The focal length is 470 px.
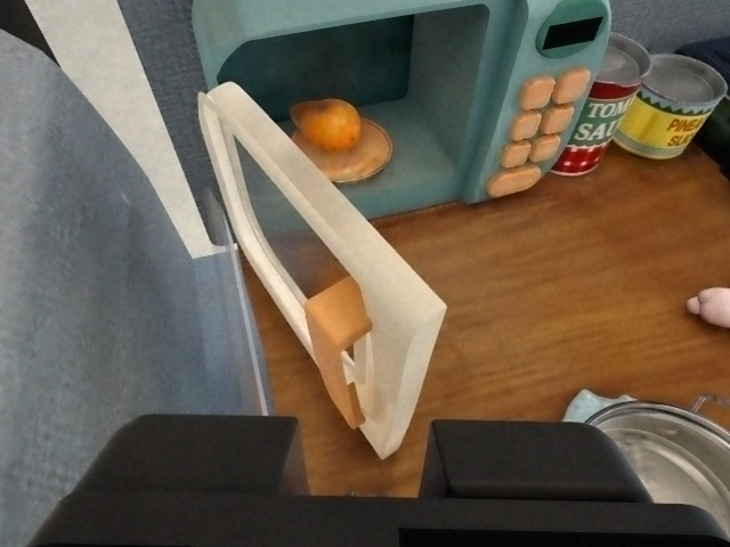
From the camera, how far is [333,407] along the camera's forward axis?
0.849 ft

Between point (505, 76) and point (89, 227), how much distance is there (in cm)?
28.4

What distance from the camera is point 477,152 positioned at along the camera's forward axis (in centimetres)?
31.1

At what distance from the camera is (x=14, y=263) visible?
0.778 ft

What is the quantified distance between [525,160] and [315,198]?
0.20 m

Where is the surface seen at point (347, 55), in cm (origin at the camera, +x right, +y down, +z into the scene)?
(-1.2, -15.5, 33.2)

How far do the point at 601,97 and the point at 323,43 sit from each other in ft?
0.63

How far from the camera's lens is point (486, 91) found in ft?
0.90

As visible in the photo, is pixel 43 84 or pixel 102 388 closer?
pixel 102 388

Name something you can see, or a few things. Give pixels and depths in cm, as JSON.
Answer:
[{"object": "orange teardrop-shaped food", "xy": [342, 127], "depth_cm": 30.2}]

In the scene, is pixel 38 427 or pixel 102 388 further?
pixel 102 388

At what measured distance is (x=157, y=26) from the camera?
0.30 metres

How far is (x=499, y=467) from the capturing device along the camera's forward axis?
4.5cm

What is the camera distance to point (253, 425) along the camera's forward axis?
5.0 centimetres

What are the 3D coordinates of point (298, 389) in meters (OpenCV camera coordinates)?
(-0.037, 0.065, 0.264)

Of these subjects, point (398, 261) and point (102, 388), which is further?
point (102, 388)

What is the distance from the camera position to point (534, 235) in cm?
33.4

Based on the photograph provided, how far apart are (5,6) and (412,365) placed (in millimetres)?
1411
